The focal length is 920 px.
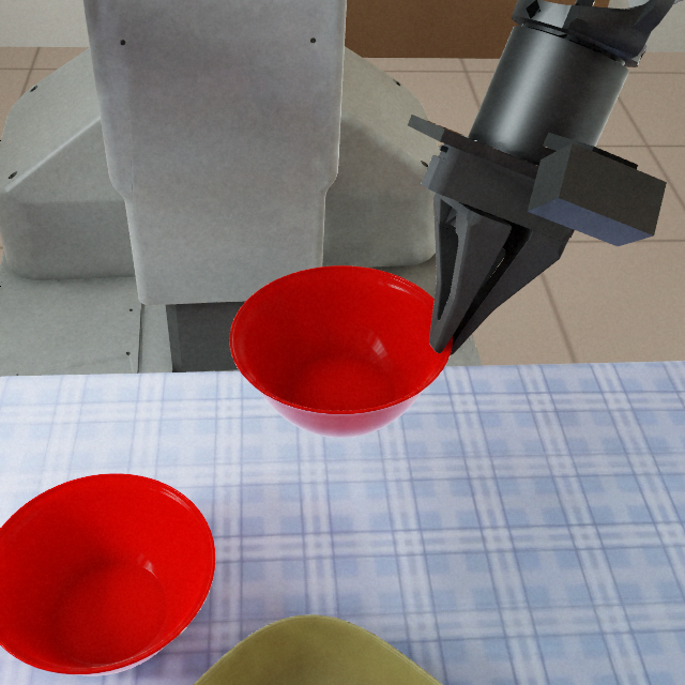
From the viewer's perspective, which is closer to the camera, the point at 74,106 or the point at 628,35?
the point at 628,35

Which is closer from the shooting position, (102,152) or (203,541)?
(203,541)

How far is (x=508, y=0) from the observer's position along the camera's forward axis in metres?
1.915

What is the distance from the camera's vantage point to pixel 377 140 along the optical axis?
3.113ft

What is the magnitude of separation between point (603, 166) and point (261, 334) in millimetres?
209

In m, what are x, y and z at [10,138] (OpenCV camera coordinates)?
(-0.359, -0.221, 0.994)

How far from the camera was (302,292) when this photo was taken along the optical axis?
500 millimetres

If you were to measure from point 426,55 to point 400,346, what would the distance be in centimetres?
161.9

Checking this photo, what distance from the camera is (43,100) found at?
1013 mm

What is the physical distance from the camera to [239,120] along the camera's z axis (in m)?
0.706

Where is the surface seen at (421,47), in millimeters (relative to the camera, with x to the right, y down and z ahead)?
(169, -633, 1971)

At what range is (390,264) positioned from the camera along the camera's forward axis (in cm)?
103.8

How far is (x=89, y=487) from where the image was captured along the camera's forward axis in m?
0.480

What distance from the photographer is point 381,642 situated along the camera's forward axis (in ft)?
1.440

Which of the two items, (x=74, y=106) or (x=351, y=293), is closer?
(x=351, y=293)

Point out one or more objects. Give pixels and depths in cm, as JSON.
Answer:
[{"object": "red bowl", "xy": [324, 356], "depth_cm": 51.0}]

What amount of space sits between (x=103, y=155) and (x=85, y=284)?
150 mm

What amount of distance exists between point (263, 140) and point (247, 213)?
7.0 cm
